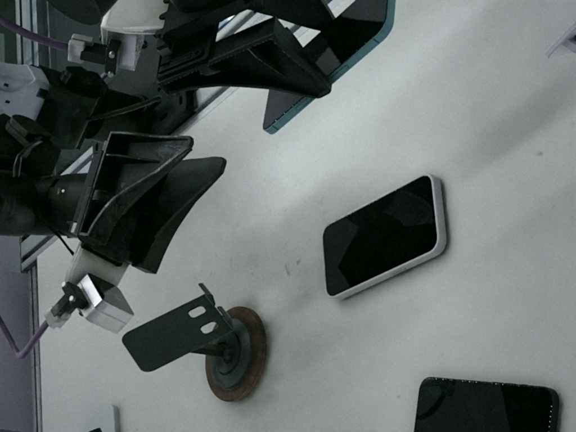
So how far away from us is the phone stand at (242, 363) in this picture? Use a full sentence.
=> Measured from the camera, the phone stand at (242, 363) is 52.1 inches away.
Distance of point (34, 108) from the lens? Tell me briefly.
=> The photo places point (34, 108) at a depth of 57.9 inches.
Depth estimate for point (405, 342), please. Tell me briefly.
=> Point (405, 342) appears at a camera distance of 45.8 inches.
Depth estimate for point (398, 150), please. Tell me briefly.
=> The depth of point (398, 150) is 48.1 inches.
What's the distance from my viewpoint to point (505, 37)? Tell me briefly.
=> The range from the camera to point (505, 37) is 44.9 inches.
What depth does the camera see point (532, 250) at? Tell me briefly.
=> Point (532, 250) has a depth from the camera of 42.1 inches.
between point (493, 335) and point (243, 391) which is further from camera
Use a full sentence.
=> Depth comparison of point (493, 335) and point (243, 391): the farther is point (243, 391).
